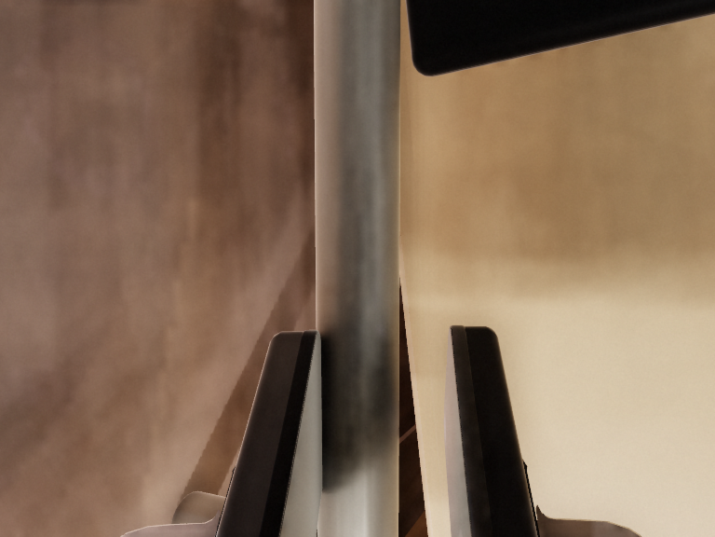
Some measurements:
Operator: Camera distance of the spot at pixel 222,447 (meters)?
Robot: 0.110 meters
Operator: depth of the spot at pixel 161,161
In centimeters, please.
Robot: 9.4 centimeters
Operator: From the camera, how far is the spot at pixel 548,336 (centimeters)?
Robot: 10.0 centimeters
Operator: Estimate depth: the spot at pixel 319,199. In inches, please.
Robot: 3.2 inches
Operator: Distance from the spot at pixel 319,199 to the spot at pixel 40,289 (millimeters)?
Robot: 37 millimeters
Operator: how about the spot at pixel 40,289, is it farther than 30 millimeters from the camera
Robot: Yes
